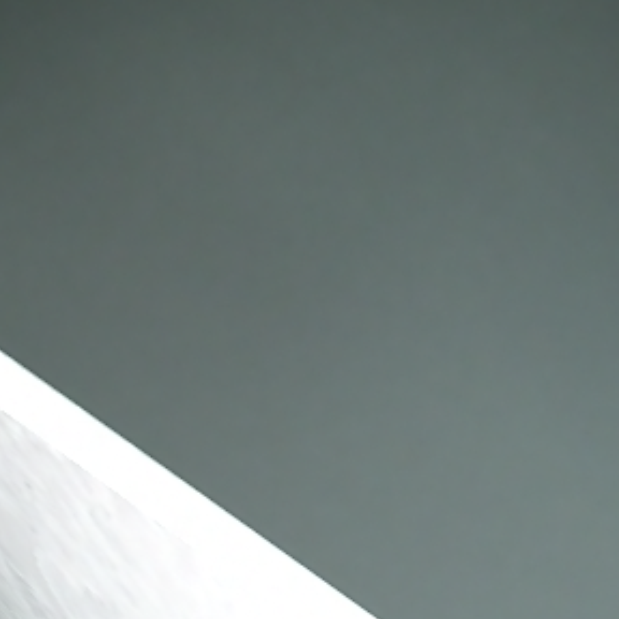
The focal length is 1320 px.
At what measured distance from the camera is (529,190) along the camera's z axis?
1.457 meters

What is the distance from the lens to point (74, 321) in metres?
1.221

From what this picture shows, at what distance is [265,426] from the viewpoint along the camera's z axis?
1.217 meters

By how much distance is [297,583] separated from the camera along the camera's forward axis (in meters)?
1.177

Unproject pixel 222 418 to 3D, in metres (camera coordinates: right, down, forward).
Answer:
(-0.080, 0.099, 1.210)

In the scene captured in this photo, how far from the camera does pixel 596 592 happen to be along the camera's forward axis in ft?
4.003

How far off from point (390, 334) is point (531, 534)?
0.232m

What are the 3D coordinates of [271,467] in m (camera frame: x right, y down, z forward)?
(-0.034, 0.142, 1.198)

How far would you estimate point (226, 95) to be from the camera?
1414 millimetres

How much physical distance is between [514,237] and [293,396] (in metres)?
0.331

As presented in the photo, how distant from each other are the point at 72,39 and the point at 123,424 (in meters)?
0.457

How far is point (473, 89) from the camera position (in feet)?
4.975

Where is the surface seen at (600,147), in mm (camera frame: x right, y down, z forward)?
(332, -186, 1520)

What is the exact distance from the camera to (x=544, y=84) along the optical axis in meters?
1.550

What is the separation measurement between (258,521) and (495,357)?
1.020 ft

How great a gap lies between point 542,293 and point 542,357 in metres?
0.079

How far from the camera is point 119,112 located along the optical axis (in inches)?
53.66
